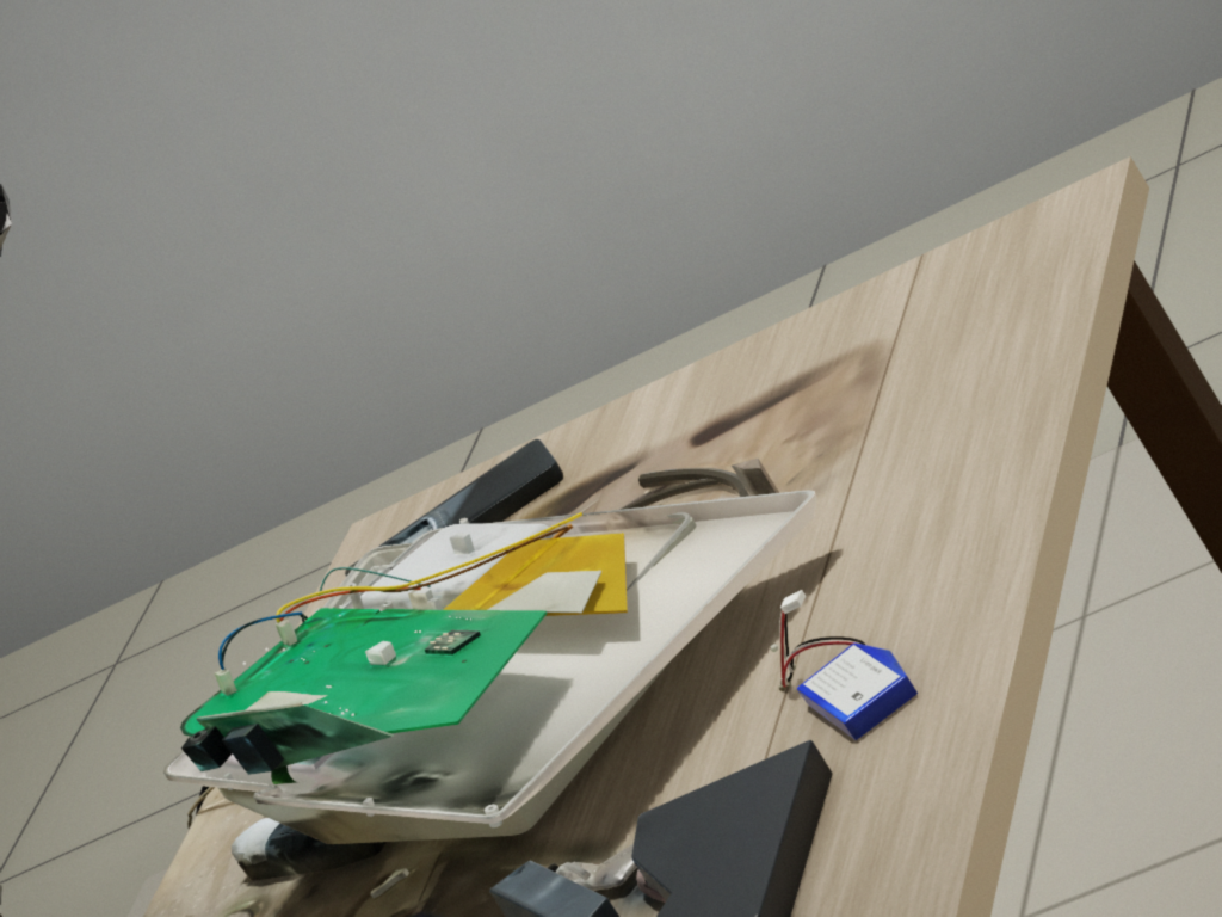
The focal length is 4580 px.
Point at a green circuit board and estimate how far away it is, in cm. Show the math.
Pixel: (426, 670)
Opposite edges: (187, 738), (538, 610)
Size in the image = √((538 - 187)² + (738 - 610)²) = 374 px
True size ≈ 19.0 cm
Distance = focal length × true size / size in the image = 4580 × 19.0 / 374 = 232.7 cm
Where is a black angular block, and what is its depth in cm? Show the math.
Pixel: (695, 843)
Opposite edges: (657, 890), (818, 820)
Size in the image = √((818 - 657)² + (890 - 820)²) = 176 px
True size ≈ 7.9 cm
Distance = focal length × true size / size in the image = 4580 × 7.9 / 176 = 205.6 cm
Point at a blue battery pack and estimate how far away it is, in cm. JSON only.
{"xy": [839, 689], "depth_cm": 214.9}
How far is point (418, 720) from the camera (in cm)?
216.0
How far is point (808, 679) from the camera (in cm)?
217.9
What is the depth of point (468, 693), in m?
2.17
